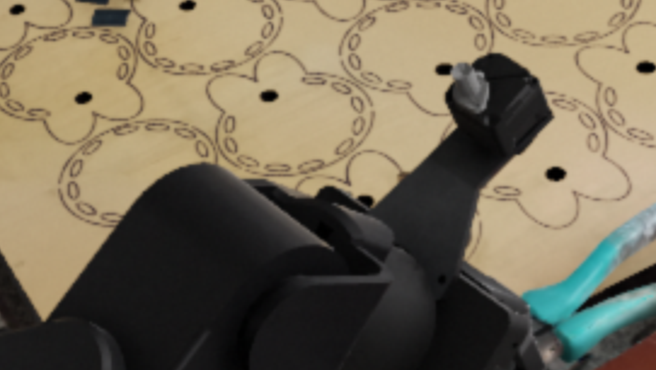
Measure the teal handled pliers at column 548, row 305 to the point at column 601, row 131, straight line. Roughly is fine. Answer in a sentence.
The actual distance between the teal handled pliers at column 548, row 305 and the point at column 601, row 131 is close to 15 centimeters.
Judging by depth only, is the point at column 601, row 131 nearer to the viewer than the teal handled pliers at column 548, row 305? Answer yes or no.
no
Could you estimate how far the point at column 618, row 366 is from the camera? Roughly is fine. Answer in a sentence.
The camera is separated from the point at column 618, row 366 by 64 centimeters.
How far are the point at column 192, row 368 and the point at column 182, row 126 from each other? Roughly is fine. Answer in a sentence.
The real-world distance between the point at column 192, row 368 and the point at column 182, row 126 is approximately 35 centimeters.
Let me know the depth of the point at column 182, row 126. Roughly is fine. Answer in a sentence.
The distance from the camera to the point at column 182, row 126 is 83 centimeters.
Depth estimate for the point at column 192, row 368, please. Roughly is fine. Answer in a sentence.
The camera is separated from the point at column 192, row 368 by 49 centimeters.
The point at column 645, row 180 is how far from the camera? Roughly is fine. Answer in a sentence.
The camera sees the point at column 645, row 180 at a depth of 77 centimeters.
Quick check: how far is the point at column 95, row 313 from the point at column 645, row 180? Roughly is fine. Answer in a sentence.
The vector from the point at column 95, row 313 to the point at column 645, row 180 has a length of 34 centimeters.
